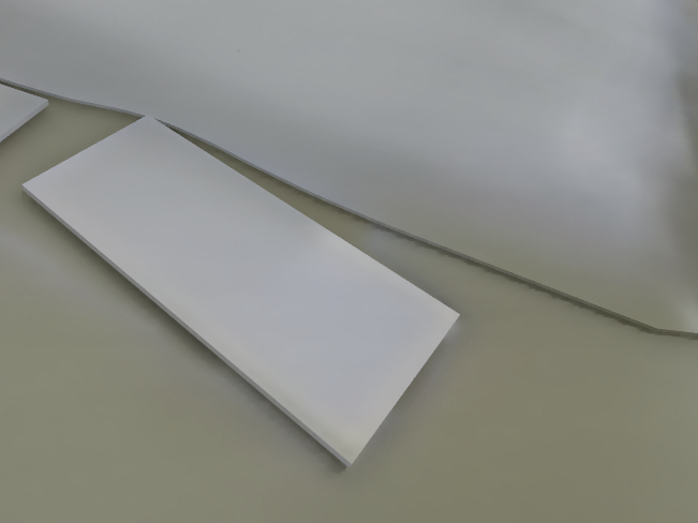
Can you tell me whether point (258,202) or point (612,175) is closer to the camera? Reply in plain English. Should be point (258,202).
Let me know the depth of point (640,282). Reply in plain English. The depth is 12.2cm.
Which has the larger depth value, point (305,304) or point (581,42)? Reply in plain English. My answer is point (581,42).
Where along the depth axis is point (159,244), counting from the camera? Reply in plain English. Roughly 9.6cm.
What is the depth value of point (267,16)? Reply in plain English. It's roughly 15.6cm from the lens.
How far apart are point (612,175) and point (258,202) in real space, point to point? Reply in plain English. Around 8.5cm, point to point.
